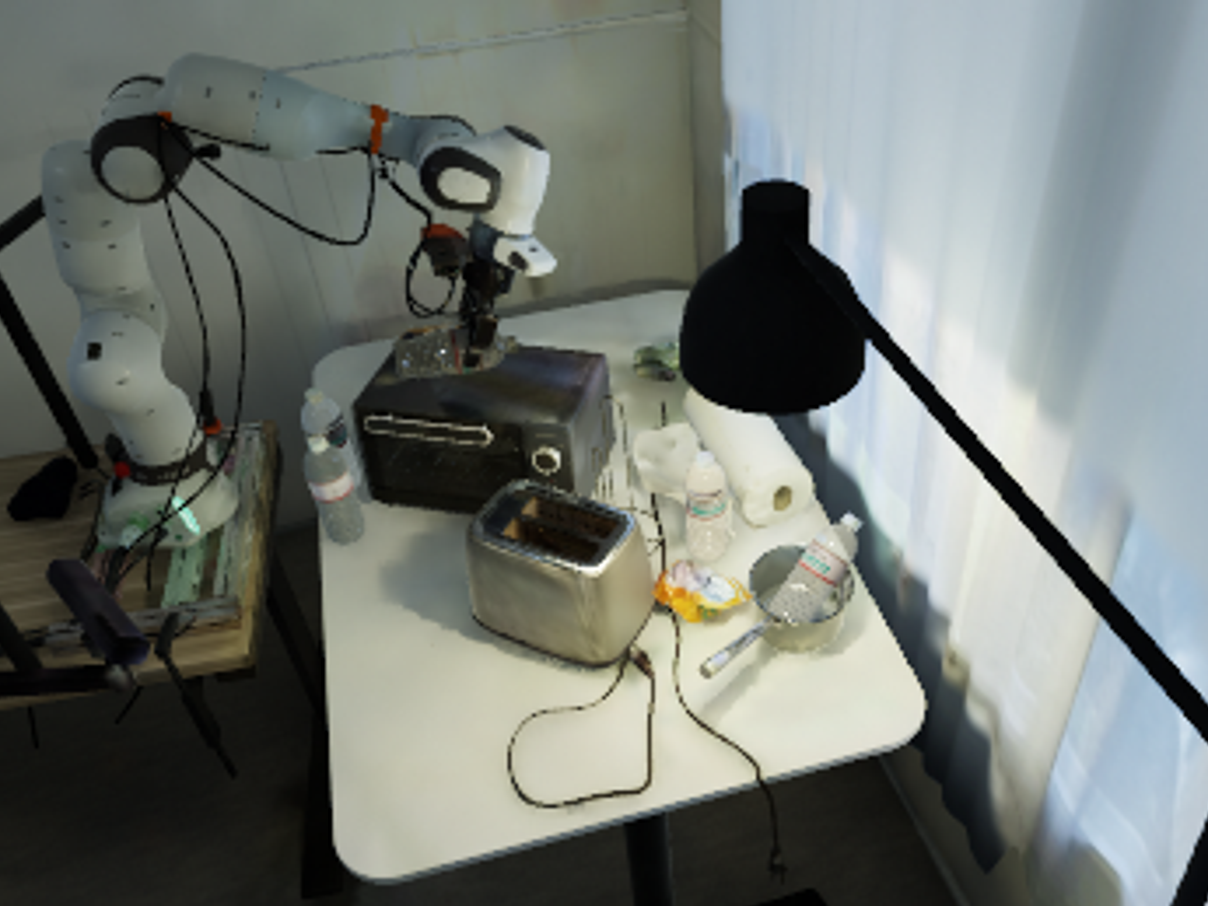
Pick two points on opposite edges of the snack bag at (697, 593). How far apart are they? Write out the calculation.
True size ≈ 11.0 cm
Opposite edges: (658, 576), (727, 607)
Size in the image = √((727 − 658)² + (607 − 576)²) = 76 px
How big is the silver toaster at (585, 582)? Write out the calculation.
True size ≈ 28.6 cm
Opposite edges: (465, 542), (654, 605)
Size in the image = √((654 − 465)² + (605 − 542)²) = 199 px
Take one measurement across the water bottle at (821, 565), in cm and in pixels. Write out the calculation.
True size ≈ 15.8 cm
Opposite edges: (787, 618), (849, 525)
Size in the image = √((849 − 787)² + (618 − 525)²) = 112 px
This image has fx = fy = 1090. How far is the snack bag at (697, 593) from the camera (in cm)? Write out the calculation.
Depth = focal length × true size / size in the image = 1090 × 11.0 / 76 = 157.8 cm
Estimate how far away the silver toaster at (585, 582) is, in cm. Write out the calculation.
Depth = focal length × true size / size in the image = 1090 × 28.6 / 199 = 156.7 cm
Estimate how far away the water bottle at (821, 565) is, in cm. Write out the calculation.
Depth = focal length × true size / size in the image = 1090 × 15.8 / 112 = 153.8 cm
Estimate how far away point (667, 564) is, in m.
1.695
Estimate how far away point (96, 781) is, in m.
2.320
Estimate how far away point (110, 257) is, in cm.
145.6
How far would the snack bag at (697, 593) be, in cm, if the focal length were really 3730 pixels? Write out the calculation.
Depth = focal length × true size / size in the image = 3730 × 11.0 / 76 = 539.9 cm
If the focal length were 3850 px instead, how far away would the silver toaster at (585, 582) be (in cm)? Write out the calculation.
Depth = focal length × true size / size in the image = 3850 × 28.6 / 199 = 553.3 cm
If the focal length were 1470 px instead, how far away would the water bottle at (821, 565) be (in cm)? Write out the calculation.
Depth = focal length × true size / size in the image = 1470 × 15.8 / 112 = 207.4 cm
